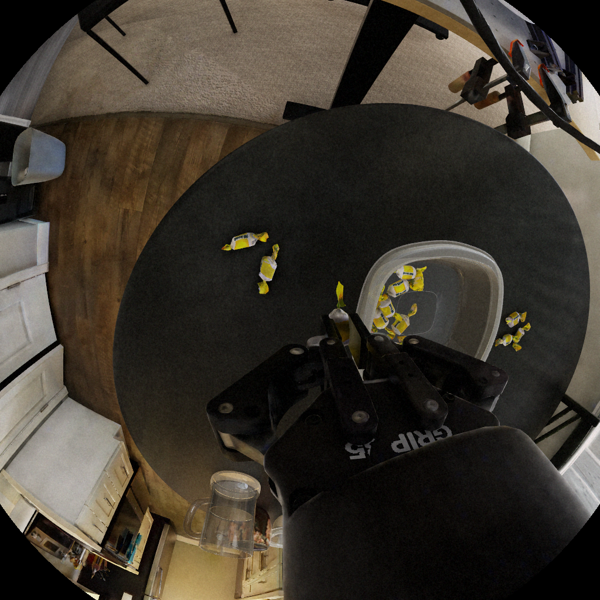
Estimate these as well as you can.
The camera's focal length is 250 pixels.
Estimate the camera's range to the clear mug at pixel x=228, y=488. In cm, please.
32.9
Which is more close to camera, the yellow sweet at pixel x=340, y=317 or the spot at pixel x=452, y=427?
spot at pixel x=452, y=427
The waste basket at pixel x=50, y=165 or the spot at pixel x=540, y=428, which one's closer?
spot at pixel x=540, y=428
Tell me which of the spot at pixel x=379, y=316 and the spot at pixel x=62, y=147 is more distant from the lens.
spot at pixel x=62, y=147
How much distance separates the camera from the spot at pixel x=192, y=477, in cm?
37.7
